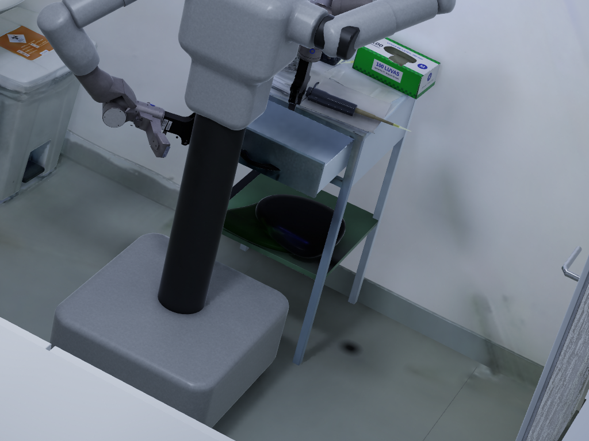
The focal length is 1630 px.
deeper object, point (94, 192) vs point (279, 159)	Point (94, 192)
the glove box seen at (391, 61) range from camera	4.42 m
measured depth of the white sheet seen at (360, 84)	4.43 m
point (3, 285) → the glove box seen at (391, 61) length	1.28 m
